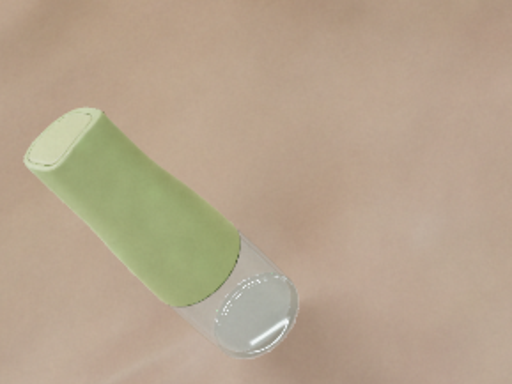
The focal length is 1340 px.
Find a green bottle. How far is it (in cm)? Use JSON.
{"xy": [241, 326], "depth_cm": 93.4}
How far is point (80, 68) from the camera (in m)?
1.284
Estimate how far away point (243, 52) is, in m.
1.161
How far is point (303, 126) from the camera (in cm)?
107.0
